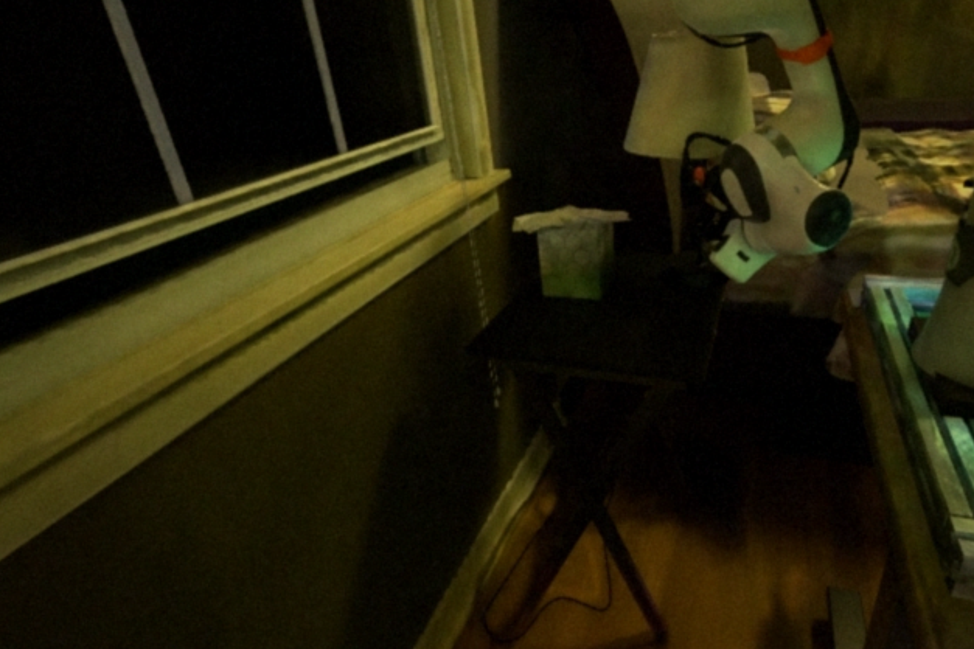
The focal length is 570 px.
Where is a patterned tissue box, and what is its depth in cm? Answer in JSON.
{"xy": [591, 270], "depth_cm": 99.7}
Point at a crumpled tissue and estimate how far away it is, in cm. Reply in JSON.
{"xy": [553, 219], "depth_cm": 99.2}
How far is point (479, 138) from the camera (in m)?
1.085
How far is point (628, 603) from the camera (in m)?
1.219
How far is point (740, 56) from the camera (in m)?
0.868
